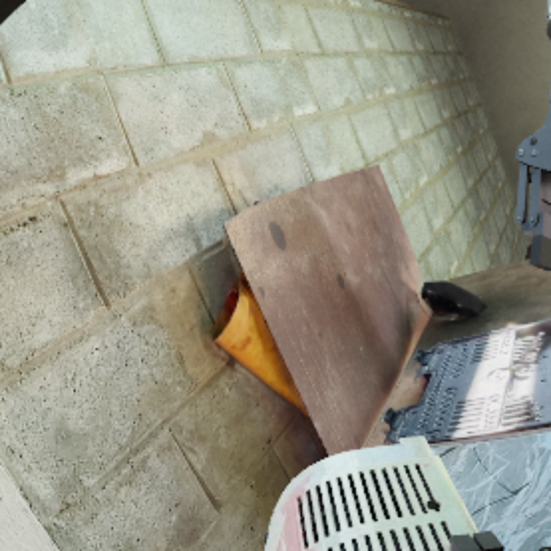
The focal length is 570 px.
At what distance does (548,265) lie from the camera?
293 mm

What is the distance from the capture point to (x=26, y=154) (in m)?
0.801

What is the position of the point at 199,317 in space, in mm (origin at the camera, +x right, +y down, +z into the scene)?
(-140, 76, 1038)

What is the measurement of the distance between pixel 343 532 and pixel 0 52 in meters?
0.863

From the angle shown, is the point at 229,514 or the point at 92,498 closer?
the point at 92,498

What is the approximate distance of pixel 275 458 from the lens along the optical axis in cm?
111.0

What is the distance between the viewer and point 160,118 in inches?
41.91

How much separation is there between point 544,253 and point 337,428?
0.947 m

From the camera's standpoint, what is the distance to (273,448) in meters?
1.113

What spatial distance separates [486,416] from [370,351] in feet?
1.440

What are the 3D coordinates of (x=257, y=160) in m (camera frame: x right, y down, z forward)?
(-0.044, -0.269, 1.308)

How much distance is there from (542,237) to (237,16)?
1288 millimetres

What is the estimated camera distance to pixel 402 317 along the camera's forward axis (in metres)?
1.660

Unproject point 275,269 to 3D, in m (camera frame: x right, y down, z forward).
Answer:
(0.000, -0.012, 1.150)

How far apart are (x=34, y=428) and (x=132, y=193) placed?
0.437 meters

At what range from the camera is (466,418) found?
104.2 centimetres

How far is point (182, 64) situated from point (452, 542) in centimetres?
114.9

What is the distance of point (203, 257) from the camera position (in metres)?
1.085

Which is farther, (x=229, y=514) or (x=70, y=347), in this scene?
(x=229, y=514)

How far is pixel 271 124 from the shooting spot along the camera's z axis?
54.84 inches
